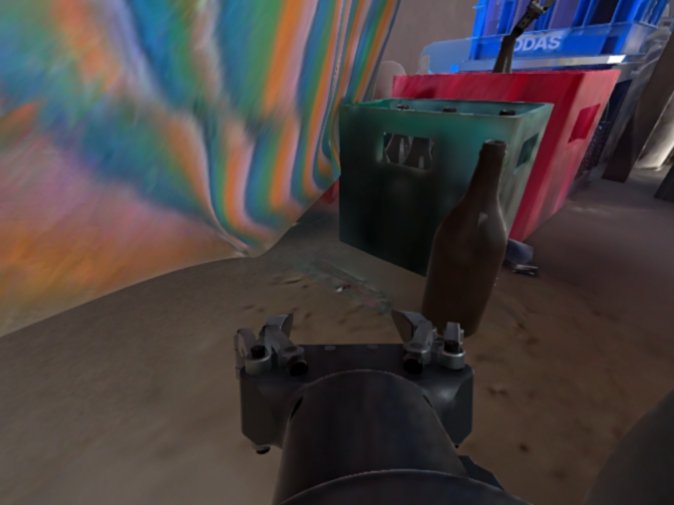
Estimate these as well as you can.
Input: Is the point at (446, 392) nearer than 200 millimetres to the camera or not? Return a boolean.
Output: True
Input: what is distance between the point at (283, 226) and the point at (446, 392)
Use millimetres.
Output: About 363 millimetres
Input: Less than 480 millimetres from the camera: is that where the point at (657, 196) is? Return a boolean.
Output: False
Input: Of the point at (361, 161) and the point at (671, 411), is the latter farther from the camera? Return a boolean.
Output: False
